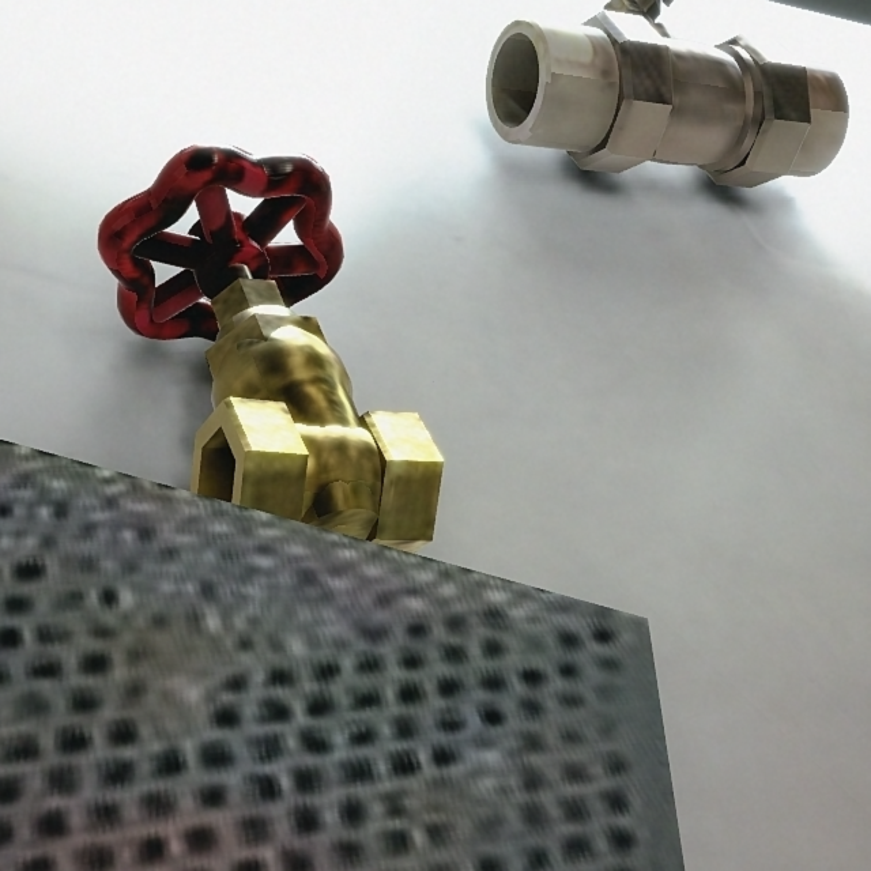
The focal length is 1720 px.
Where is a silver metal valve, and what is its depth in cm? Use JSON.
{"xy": [629, 89], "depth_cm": 42.7}
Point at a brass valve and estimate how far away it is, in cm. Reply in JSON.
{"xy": [268, 373], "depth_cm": 28.5}
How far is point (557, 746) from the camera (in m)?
0.208
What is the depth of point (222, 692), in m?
0.196
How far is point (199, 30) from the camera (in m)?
0.447
